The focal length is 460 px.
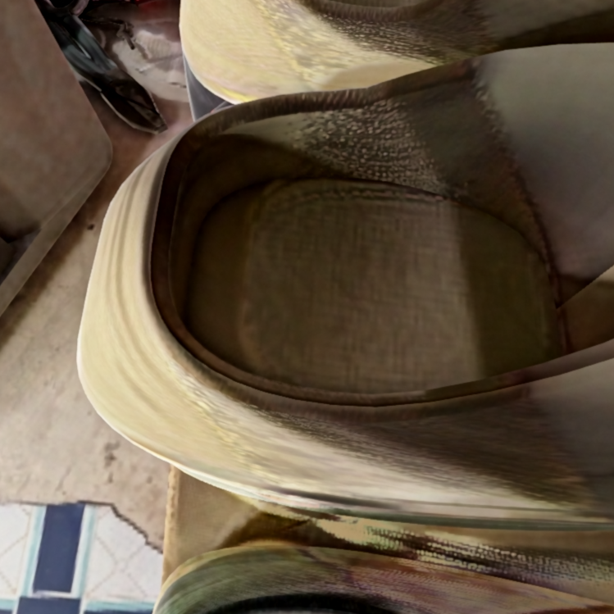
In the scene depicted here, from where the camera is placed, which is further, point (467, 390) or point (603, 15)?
point (603, 15)

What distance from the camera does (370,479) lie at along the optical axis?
0.304 feet

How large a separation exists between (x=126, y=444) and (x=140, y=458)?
0.014 meters

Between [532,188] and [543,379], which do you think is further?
[532,188]

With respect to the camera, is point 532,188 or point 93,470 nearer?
point 532,188

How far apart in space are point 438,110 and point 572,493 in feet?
0.287

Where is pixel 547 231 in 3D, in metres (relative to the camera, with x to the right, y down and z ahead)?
(0.060, -0.019, 0.120)

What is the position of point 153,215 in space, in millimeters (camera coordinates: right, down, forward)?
(-33, -19, 95)

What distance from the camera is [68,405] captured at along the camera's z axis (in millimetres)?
305

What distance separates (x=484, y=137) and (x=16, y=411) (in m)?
0.327

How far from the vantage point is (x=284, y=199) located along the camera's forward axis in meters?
0.124

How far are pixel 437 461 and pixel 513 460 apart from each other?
0.046 ft

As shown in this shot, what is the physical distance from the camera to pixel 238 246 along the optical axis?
0.117 metres

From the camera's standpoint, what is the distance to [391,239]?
0.401ft

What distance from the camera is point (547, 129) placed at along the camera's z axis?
103mm

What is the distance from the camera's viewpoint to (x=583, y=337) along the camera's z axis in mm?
108

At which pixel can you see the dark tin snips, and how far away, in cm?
(126, 106), 38.8 cm

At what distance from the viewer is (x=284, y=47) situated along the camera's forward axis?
133 mm
